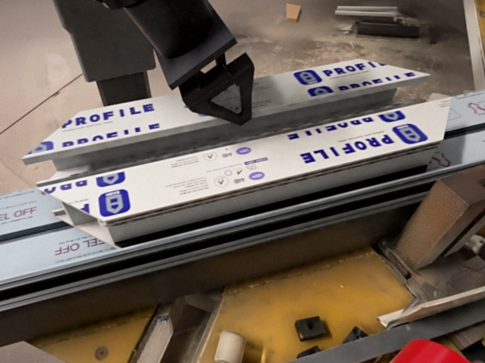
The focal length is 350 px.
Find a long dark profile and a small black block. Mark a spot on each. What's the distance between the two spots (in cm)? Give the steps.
Long dark profile: pixel (100, 277), depth ~ 27.8 cm
Small black block: pixel (304, 333), depth ~ 29.3 cm
Difference across the image ~ 17.2 cm
Depth difference = 29.3 - 27.8 = 1.5 cm
Total distance = sqrt(difference across the image**2 + depth difference**2) = sqrt(17.2**2 + 1.5**2) = 17.3 cm
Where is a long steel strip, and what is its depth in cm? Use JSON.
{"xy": [364, 352], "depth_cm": 27.0}
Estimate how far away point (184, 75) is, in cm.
29.0
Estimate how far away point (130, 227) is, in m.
0.315
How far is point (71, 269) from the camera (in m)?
0.285
